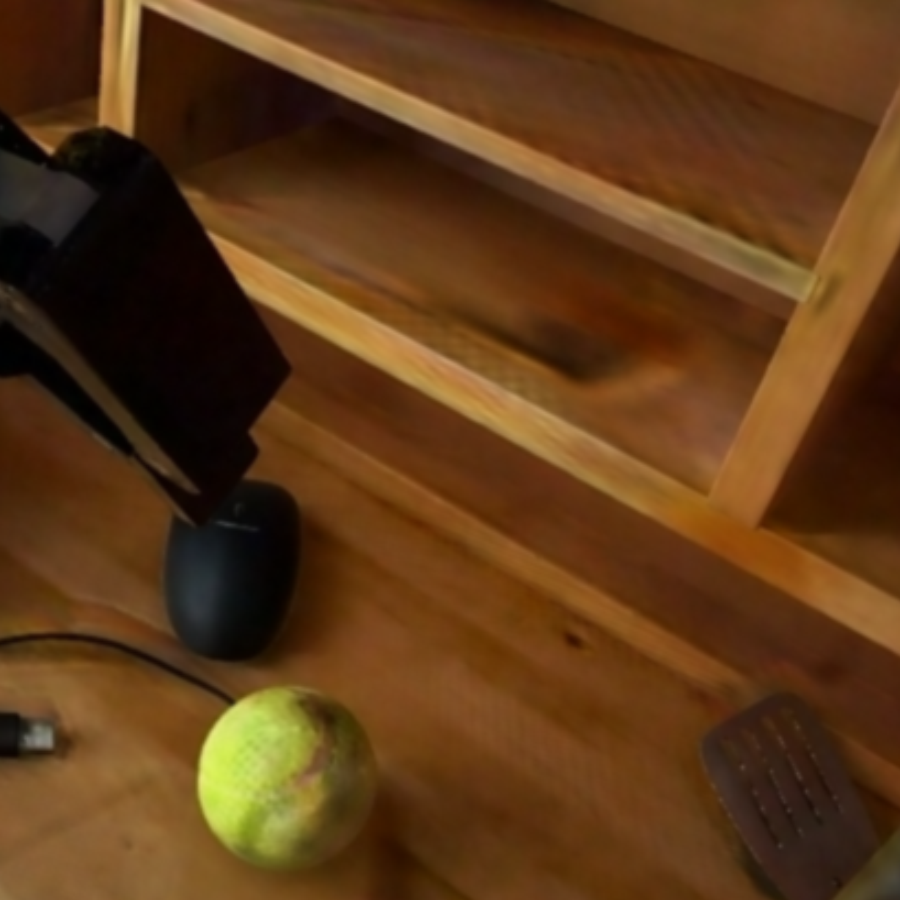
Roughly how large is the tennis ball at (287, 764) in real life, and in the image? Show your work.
True size ≈ 6.2 cm
Edges: (287, 687), (287, 871)
Apparent size = 871 − 687 = 184 px
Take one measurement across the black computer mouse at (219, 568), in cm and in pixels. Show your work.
True size ≈ 5.9 cm
Edges: (163, 563), (299, 575)
Apparent size = √((299 − 163)² + (575 − 563)²) = 137 px
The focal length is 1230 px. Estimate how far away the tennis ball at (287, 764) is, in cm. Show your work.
Distance = focal length × true size / apparent size = 1230 × 6.2 / 184 = 41.4 cm
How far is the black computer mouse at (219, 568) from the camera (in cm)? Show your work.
Distance = focal length × true size / apparent size = 1230 × 5.9 / 137 = 53.0 cm
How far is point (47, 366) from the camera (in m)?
0.207
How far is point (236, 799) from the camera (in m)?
0.409
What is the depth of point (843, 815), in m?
0.489
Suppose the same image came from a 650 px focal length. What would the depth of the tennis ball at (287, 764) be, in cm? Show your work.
Distance = focal length × true size / apparent size = 650 × 6.2 / 184 = 21.9 cm
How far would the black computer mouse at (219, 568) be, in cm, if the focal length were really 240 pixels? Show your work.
Distance = focal length × true size / apparent size = 240 × 5.9 / 137 = 10.3 cm
